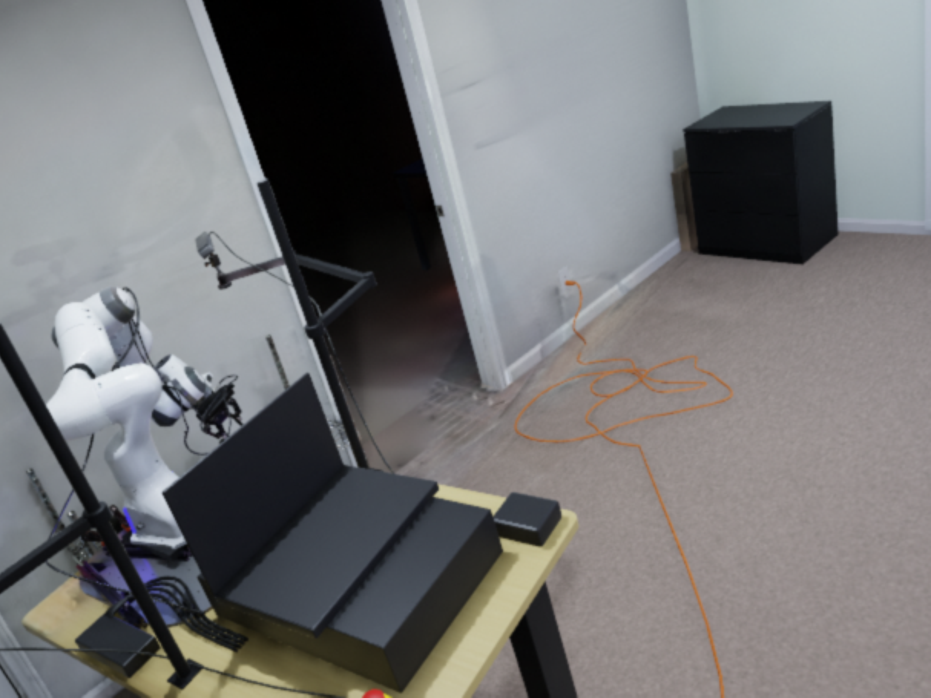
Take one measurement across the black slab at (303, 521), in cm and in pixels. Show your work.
Actual span ≈ 35.9 cm
Edge pixels: (216, 447), (367, 576)
Span in the image = √((367 − 216)² + (576 − 447)²) = 199 px
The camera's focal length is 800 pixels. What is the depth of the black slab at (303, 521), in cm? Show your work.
Depth = focal length × actual span / span in the image = 800 × 35.9 / 199 = 144.3 cm
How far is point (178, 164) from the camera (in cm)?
262.6
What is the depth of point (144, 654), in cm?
152.1
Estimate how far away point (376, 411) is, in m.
4.002
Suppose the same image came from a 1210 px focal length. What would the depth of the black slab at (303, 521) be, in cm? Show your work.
Depth = focal length × actual span / span in the image = 1210 × 35.9 / 199 = 218.3 cm
